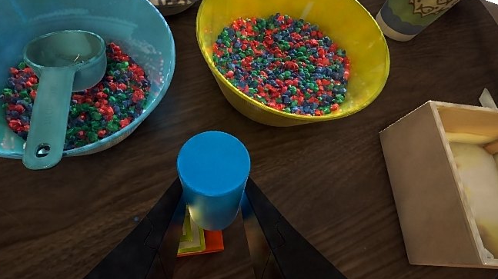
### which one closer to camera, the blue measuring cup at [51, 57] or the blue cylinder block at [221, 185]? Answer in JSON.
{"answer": "blue cylinder block"}

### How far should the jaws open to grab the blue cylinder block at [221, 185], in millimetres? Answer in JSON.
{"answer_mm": 25}

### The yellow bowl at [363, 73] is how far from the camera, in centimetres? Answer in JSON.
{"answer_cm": 24.5}

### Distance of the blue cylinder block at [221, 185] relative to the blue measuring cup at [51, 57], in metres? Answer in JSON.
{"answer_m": 0.226}

